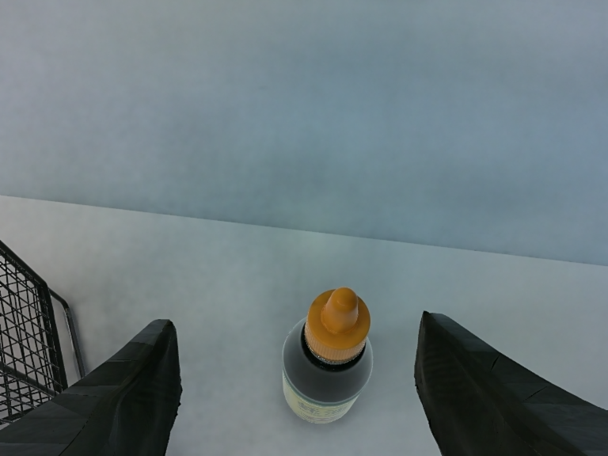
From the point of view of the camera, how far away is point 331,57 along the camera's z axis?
255 mm

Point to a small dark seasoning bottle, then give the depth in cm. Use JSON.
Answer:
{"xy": [306, 389], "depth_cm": 25.7}

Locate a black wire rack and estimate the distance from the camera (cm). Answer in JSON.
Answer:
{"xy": [69, 318], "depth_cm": 36.4}

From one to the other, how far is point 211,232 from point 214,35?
0.199 metres

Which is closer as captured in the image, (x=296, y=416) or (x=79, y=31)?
(x=79, y=31)

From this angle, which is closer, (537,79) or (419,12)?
(419,12)

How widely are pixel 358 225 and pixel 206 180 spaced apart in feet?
0.444

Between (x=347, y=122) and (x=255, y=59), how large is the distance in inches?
2.82

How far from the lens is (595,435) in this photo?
64 millimetres

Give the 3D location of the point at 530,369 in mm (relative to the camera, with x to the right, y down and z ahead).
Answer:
(180, 112, 362)

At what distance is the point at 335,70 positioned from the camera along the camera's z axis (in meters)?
0.262

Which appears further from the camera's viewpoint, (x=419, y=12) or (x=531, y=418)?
(x=419, y=12)

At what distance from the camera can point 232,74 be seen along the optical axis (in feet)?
0.898

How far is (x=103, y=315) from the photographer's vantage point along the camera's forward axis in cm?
37.2

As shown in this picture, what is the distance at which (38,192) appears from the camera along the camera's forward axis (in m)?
0.417

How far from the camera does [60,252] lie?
0.399m

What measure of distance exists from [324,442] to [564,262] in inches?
10.42

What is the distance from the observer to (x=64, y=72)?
0.287m

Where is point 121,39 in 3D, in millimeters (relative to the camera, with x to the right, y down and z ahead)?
(-104, -107, 261)
